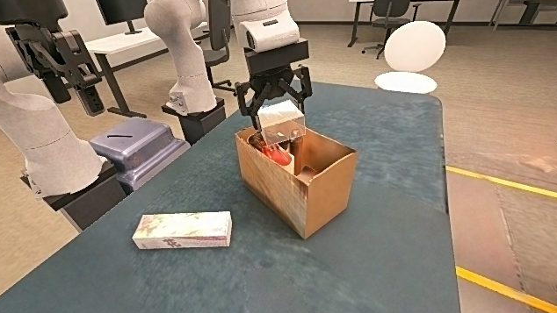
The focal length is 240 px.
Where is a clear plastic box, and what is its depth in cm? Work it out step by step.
Position in the image: (274, 131)
Endpoints: (261, 128), (303, 115)
Size in pixels = √((303 - 261)² + (128 - 115)²) = 44 px
Physical size ≈ 8.4 cm
Depth = focal length × physical size / size in pixels = 240 × 8.4 / 44 = 45.8 cm
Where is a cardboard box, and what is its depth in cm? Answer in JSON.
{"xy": [295, 198], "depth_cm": 44.7}
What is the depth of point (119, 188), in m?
0.722
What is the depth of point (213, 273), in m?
0.449
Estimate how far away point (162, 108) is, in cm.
101.0
